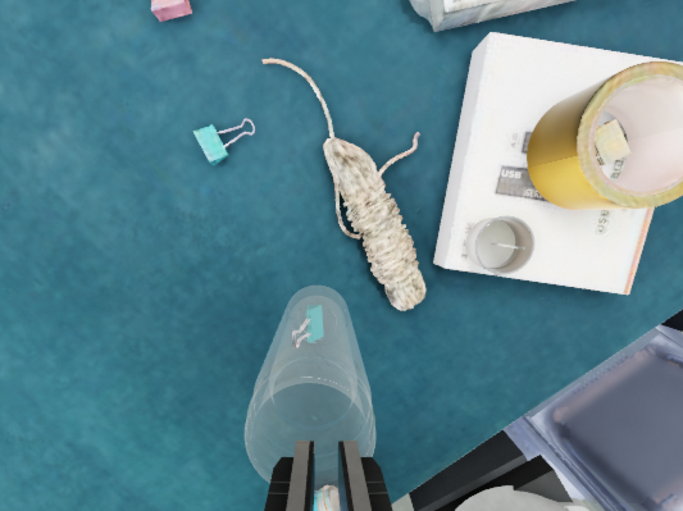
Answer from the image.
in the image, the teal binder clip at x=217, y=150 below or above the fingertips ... above
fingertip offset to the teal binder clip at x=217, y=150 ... 10.1 cm left; 15.7 cm up; 20.9 cm forward
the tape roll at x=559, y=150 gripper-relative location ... 18.1 cm right; 14.4 cm up; 14.5 cm forward
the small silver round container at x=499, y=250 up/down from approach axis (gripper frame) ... 6.3 cm up
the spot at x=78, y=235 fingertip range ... 34.2 cm
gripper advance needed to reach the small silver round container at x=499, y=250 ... 17.7 cm
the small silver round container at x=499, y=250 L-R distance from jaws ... 15.9 cm right
